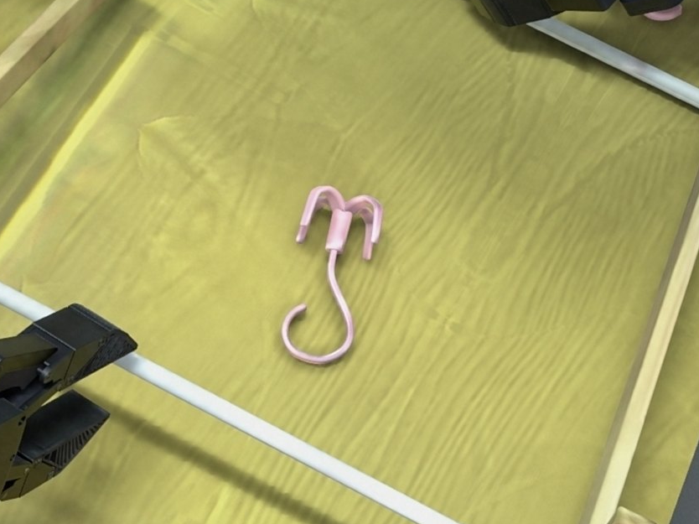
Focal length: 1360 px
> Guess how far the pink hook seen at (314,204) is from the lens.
87.5 centimetres.
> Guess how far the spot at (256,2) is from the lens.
100.7 centimetres.
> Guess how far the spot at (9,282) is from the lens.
87.6 centimetres.
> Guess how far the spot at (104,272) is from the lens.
88.9 centimetres.
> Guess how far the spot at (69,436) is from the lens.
69.5 centimetres.
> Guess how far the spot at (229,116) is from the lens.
95.9 centimetres.
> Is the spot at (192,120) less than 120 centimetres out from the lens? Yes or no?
Yes.
